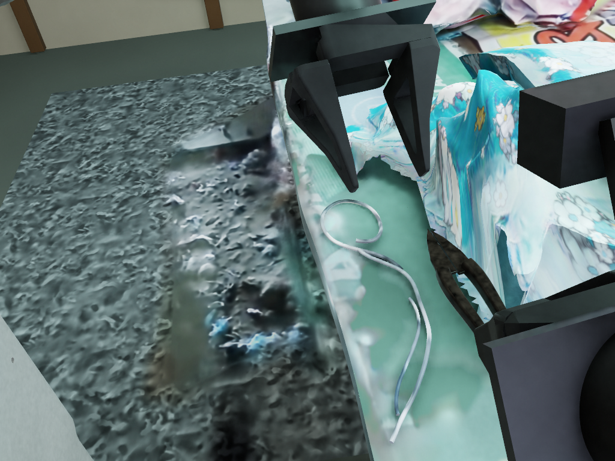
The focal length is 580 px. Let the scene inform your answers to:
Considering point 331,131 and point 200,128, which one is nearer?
point 331,131

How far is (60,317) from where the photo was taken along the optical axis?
155.2 centimetres

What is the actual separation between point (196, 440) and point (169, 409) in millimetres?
110

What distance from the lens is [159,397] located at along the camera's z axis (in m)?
1.339

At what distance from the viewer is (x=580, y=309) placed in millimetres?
194

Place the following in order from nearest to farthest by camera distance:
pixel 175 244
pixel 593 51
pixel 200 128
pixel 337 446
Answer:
pixel 593 51
pixel 337 446
pixel 175 244
pixel 200 128

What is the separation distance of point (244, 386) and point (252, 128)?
1126 mm

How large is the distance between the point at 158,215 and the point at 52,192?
0.435 meters

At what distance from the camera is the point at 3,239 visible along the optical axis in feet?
5.959

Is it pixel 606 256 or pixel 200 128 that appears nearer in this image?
pixel 606 256

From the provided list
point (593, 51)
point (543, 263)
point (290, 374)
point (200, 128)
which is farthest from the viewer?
point (200, 128)

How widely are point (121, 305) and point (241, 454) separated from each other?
1.883ft

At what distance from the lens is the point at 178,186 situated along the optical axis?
1.944 m

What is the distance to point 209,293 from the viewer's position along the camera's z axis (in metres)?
1.570

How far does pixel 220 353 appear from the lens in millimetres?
1418

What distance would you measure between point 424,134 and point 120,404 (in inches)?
47.05

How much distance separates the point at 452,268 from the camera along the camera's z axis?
0.311 meters

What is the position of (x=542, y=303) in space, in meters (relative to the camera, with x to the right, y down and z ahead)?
(0.082, 0.025, 0.200)

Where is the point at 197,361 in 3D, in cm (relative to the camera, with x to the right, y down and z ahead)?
(-26.8, 32.1, 140.5)

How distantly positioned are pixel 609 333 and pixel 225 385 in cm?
125.3

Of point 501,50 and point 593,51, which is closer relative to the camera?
point 593,51

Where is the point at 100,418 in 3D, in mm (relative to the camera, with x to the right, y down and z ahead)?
(-472, 428, 1312)

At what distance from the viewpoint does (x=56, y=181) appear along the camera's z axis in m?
2.030
